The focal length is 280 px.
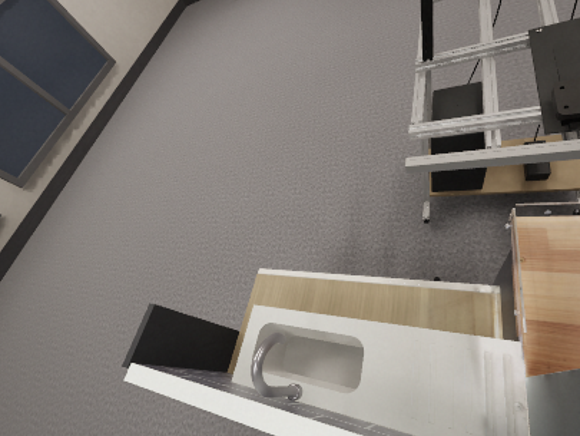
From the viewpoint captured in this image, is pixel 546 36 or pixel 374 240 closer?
pixel 546 36

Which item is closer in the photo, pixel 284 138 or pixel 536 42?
pixel 536 42

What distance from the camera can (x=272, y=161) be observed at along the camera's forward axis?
63.56 inches

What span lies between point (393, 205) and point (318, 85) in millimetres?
1054

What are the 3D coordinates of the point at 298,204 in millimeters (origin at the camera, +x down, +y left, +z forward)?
(-62, -56, 1358)

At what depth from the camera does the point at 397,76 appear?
152.6 cm

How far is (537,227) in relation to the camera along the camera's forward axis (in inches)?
13.01

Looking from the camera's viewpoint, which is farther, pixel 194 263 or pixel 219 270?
pixel 194 263

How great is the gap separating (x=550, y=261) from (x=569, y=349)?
0.10m

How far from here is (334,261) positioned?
43.55 inches

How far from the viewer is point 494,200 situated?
37.32 inches

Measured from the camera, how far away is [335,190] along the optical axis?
1302 millimetres

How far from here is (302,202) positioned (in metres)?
1.35

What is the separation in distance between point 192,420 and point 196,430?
0.137ft

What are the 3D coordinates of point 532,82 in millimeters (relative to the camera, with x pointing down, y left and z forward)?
(-568, -1030, 1137)

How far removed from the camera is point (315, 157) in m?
1.48

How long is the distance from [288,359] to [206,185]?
144.6cm
